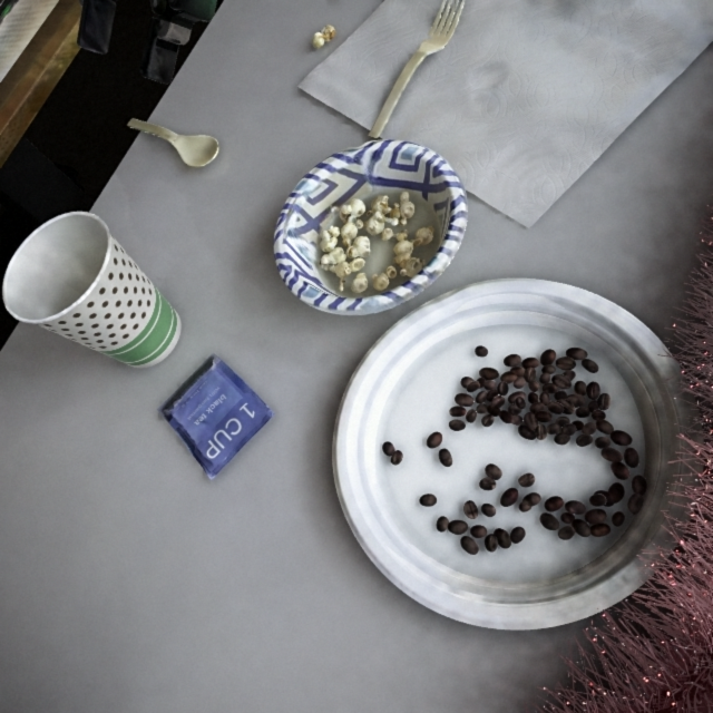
Length of the straight line joining the red tinsel garland at [689, 675] and the paper cup at [62, 290]?
About 48.1 centimeters
How far back from the lens is the blue sachet at [211, 391]?
About 51.1 centimeters
quick q: the point at [421, 204] under 30 centimeters from the cam? Answer yes or no.
No
whats closer to the camera the red tinsel garland at [689, 675] or the paper cup at [62, 290]
The red tinsel garland
